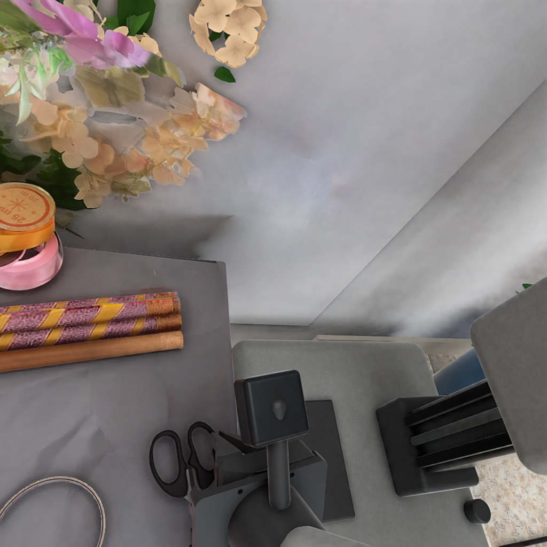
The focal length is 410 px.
How much distance separates the camera from the pink ribbon roll @ <37, 271>? Roughly is fine.
About 15 inches.
Tell me: the point at <304, 509> or the brown stick @ <68, 354>, which is nearer the camera?
The point at <304, 509>.
Depth-wise, which is further back, the black scissors @ <182, 478> or the patterned cylinder @ <171, 306>?
The patterned cylinder.
Work out how far the point at <176, 297> is from the camera's viewpoint. Roughly is fine.
About 17 inches.
From where the camera is, is the point at <508, 225> the more distant one compared to the point at <106, 157>? True or false?
True.
Along the viewing direction, how far away is the point at <521, 431>? Roughly is fine.
About 16 inches.
The point at <397, 450> is how far from the camera? Roughly is fine.
About 29 inches.
From this vantage point, how far off is the point at <0, 40>? Roughly is fine.
About 10 inches.
